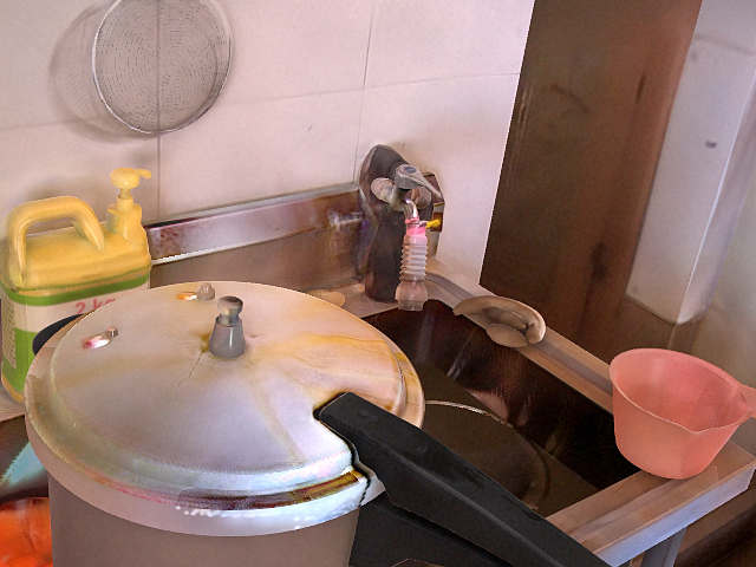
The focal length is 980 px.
What's the end-to-end length of the pressure regulator weight near (229,307) (inches)? 1.9
Looking at the pressure regulator weight near (229,307), how wide is it (inches)? 0.9
Please determine how far apart the pressure regulator weight near (229,307) and the pink plastic water ladle near (686,416) are. Measure in inches. 24.8
